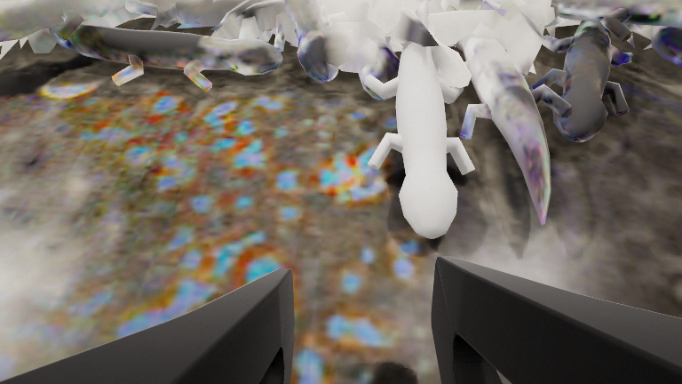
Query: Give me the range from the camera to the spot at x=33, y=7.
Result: 13.7 cm.
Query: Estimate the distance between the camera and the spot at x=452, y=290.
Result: 6.4 cm.
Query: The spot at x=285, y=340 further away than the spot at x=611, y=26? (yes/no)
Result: No.
